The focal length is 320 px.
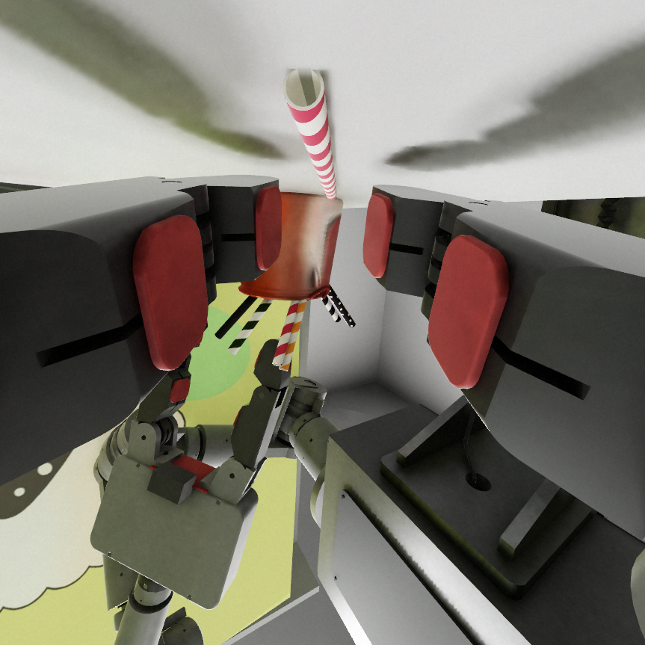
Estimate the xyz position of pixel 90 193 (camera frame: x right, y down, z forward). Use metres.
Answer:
(-0.054, -0.030, 0.072)

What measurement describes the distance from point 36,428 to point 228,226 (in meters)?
0.084

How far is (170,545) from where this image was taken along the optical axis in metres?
0.381

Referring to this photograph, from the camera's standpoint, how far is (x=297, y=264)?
306 mm

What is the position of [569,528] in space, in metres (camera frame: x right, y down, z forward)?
(0.229, 0.188, 0.307)

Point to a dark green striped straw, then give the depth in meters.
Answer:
[247,326], 0.314 meters

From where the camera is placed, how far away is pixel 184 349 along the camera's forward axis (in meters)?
0.080

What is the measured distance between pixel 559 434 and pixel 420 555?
0.329m

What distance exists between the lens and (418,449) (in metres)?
0.371

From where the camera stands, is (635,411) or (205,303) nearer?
(635,411)

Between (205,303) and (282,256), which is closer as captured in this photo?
(205,303)

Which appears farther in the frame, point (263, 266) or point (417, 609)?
point (417, 609)

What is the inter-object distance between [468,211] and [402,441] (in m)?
0.400

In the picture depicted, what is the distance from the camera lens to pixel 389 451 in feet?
1.357

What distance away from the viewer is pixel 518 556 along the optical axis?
27.8 centimetres

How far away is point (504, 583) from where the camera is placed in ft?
0.859

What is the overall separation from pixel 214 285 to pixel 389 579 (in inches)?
15.11

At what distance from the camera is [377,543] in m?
0.365
